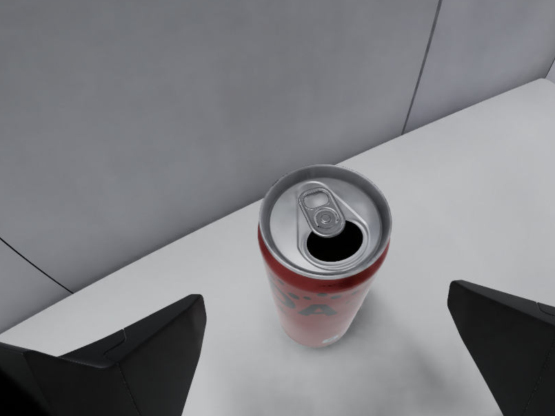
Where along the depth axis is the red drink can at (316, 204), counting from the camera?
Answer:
138 mm
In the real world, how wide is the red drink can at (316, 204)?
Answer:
52 mm
